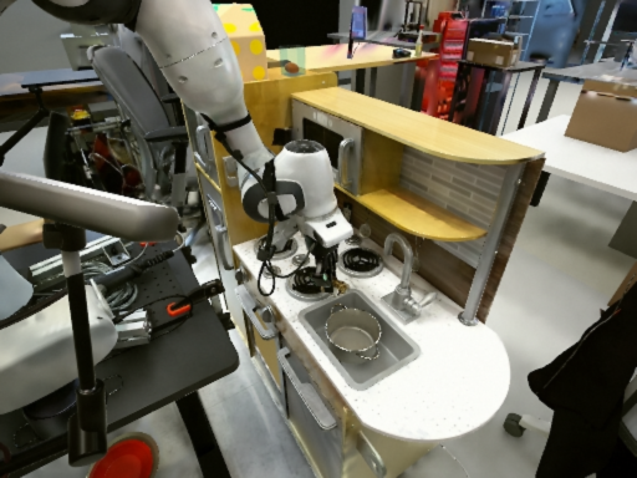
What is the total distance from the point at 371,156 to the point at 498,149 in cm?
27.6

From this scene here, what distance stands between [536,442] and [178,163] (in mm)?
1680

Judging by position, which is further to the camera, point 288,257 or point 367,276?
point 288,257

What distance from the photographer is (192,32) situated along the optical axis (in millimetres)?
465

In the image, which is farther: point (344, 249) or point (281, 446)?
point (281, 446)

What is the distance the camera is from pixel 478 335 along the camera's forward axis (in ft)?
2.670

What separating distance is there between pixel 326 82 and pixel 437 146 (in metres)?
0.509

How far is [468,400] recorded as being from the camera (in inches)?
26.98

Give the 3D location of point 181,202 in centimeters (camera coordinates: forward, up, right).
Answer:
(163.0, 16.7, -62.6)

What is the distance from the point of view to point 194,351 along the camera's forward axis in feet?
2.019

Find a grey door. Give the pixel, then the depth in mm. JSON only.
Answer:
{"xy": [311, 432], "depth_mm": 1005}

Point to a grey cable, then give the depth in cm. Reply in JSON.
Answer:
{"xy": [122, 299], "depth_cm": 68.0}

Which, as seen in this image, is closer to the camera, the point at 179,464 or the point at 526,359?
the point at 179,464

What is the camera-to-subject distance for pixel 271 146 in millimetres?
1015

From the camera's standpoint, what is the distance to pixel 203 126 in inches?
36.75

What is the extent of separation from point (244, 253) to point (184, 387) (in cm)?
55.2

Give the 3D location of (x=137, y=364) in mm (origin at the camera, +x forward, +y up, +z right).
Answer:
(596, -208, -301)

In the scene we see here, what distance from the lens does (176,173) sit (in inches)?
61.17

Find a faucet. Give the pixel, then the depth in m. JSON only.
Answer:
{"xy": [408, 268], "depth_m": 0.797}

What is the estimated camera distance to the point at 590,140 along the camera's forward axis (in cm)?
176.4
